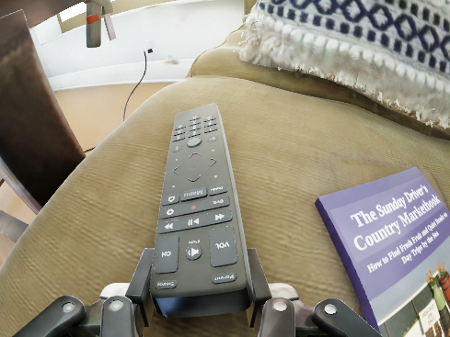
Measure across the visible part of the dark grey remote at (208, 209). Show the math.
Real span ≈ 4.3 cm
Endpoints: (158, 217), (239, 205)
Span in the image = √((239 − 158)² + (217 − 205)²) = 82 px
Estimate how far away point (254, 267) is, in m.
0.091
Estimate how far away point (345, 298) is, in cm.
10.4
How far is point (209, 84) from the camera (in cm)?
32.2
